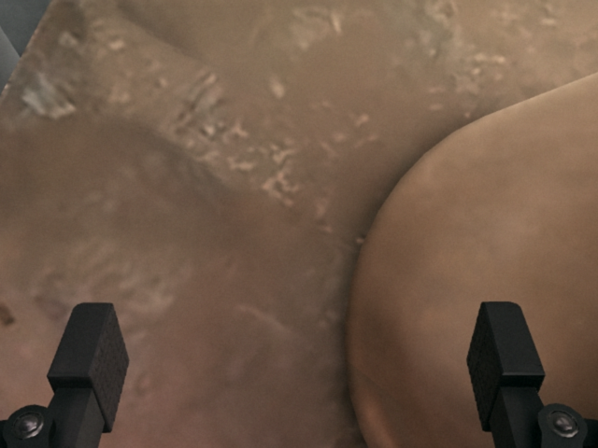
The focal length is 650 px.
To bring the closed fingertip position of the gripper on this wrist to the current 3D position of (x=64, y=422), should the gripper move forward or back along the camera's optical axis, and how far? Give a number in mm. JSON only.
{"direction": "back", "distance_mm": 19}

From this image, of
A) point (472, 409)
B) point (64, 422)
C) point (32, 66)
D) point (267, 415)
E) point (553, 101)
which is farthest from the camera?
point (267, 415)

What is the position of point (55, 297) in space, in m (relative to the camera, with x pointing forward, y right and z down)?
(0.277, -0.103, 0.031)

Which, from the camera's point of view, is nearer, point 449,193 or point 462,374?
point 462,374

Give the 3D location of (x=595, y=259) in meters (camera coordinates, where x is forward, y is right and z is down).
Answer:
(0.144, 0.066, 0.008)

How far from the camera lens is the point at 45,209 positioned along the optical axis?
10.85 inches

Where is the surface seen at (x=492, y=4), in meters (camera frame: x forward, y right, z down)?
(0.329, 0.098, -0.111)

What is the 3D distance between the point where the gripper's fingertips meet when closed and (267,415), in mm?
185

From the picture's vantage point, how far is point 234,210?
29.6 cm

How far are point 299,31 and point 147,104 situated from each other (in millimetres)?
78

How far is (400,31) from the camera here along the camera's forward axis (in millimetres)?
316

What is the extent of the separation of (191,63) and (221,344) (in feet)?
0.41

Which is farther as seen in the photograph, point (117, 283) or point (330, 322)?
point (330, 322)

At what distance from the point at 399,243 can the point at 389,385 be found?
0.06m

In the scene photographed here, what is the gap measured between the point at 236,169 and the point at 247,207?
18 mm

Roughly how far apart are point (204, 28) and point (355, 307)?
0.469 ft

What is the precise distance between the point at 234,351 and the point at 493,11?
0.693 ft

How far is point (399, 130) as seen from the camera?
316mm

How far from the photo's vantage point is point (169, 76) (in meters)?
0.29

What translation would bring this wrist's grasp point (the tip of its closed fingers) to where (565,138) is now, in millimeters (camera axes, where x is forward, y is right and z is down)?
(60, 78, -47)

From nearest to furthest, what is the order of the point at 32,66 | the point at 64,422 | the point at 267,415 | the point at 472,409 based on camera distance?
the point at 64,422 < the point at 472,409 < the point at 32,66 < the point at 267,415

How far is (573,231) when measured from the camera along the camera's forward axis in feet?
0.52

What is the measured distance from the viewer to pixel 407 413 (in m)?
0.23

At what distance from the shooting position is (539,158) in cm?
19.5

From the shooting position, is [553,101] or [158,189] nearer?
[553,101]

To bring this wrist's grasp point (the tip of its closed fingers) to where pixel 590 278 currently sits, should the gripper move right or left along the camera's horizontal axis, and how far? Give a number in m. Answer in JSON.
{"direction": "right", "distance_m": 0.065}

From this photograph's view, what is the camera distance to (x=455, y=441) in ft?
0.63
